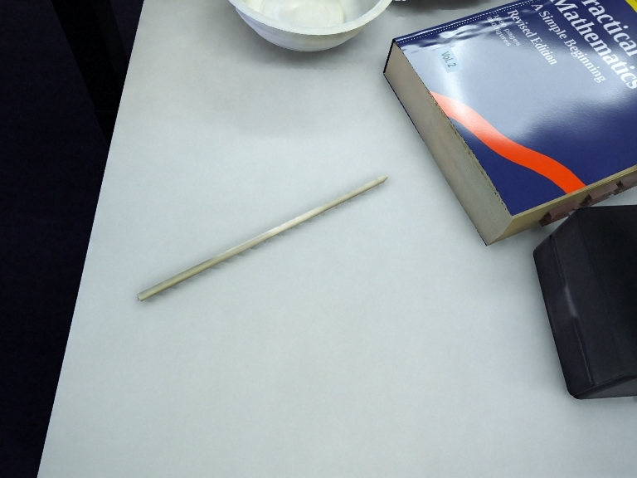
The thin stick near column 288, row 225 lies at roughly 46.1 cm from the camera.
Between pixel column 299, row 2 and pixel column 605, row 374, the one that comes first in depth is pixel column 605, row 374.
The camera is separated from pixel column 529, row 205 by 43.5 cm.
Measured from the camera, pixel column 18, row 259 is 123.2 cm away.
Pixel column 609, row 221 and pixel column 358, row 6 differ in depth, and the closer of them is pixel column 609, row 221.
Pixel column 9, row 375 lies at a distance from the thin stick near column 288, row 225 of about 90.4 cm.
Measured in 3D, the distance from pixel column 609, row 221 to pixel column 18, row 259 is 114.7 cm.
